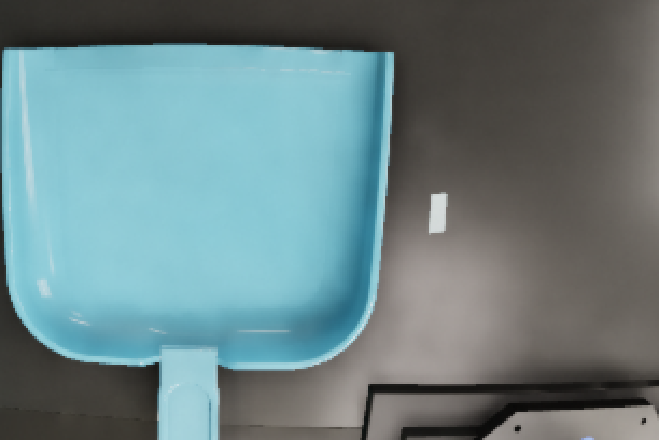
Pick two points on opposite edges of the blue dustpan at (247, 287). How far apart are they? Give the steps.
Physical size ≈ 14.6 cm
Edges: (9, 287), (376, 287)
Apparent size = 376 - 9 = 367 px
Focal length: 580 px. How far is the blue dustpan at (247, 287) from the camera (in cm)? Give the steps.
Distance from the camera = focal length · physical size / apparent size = 580 · 14.6 / 367 = 23.1 cm
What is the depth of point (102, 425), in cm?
27.0
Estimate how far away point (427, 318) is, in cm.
25.5
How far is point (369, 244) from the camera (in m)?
0.219
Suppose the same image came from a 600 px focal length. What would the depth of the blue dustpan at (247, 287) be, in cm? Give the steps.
Distance from the camera = focal length · physical size / apparent size = 600 · 14.6 / 367 = 23.9 cm
